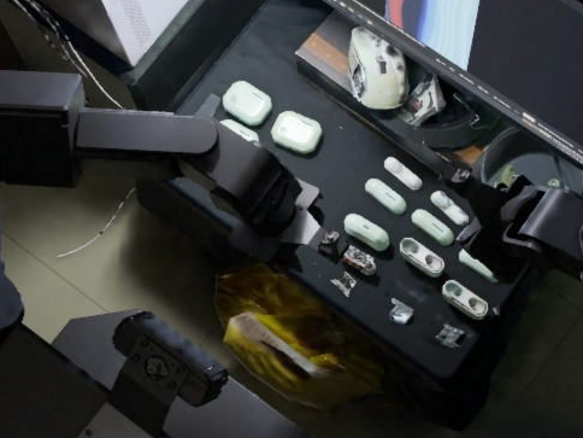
Q: Estimate the real-world distance between the pale green case near column 246, row 100 and the yellow bag near column 294, row 343.
A: 0.32 m
Q: Distance of point column 68, row 202 from the lens?
A: 2.16 m
Q: Length of the straight line joining point column 68, row 202 and point column 557, row 181?
A: 0.74 m
Q: So how far is point column 98, row 328 from point column 472, row 420?
A: 0.54 m
Q: Guess how far point column 98, row 328 is from the lens.
A: 1.85 m
Q: Less than 0.78 m from the camera: is that where the yellow bag near column 294, row 343 is?
A: Nope
